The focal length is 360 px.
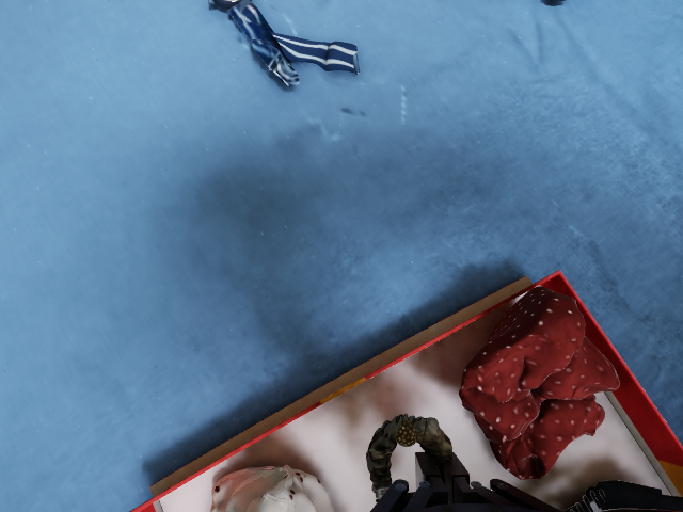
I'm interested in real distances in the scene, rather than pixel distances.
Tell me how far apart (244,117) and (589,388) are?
0.928 ft

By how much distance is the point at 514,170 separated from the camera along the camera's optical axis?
0.908 feet

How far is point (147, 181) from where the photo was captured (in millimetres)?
271

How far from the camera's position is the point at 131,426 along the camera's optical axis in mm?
225

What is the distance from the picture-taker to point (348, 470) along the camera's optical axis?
216 mm

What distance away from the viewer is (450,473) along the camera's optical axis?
0.153m

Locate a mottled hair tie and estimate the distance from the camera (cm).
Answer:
(403, 426), 16.6 cm

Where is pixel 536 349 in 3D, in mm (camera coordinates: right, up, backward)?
(93, -45, -174)

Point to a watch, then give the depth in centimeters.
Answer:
[335,54], 28.4 centimeters

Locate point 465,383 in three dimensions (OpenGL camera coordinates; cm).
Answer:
(6.0, -6.2, -17.5)

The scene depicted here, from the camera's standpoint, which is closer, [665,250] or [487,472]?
[487,472]

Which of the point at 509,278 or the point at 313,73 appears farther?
the point at 313,73

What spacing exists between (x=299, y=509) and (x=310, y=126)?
0.246m

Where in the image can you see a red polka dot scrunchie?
[520,393]

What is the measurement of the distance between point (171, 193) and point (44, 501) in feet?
0.670

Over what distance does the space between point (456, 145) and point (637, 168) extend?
13.5 centimetres

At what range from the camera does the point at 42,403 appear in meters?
0.229

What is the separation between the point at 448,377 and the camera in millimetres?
228

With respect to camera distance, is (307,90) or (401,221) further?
(307,90)

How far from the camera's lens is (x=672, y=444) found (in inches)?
7.62
